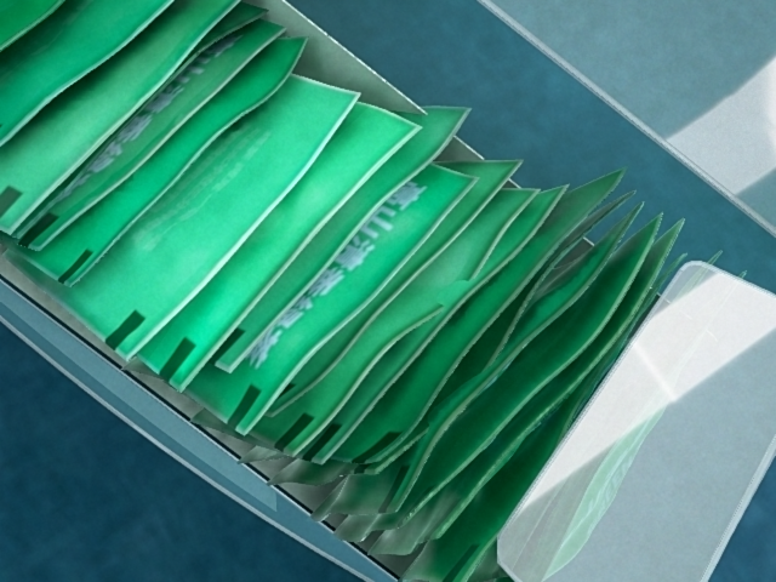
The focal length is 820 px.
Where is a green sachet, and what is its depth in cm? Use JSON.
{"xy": [555, 298], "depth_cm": 17.4}
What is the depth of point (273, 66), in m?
0.212
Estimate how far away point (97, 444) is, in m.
0.221
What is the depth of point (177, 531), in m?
0.221
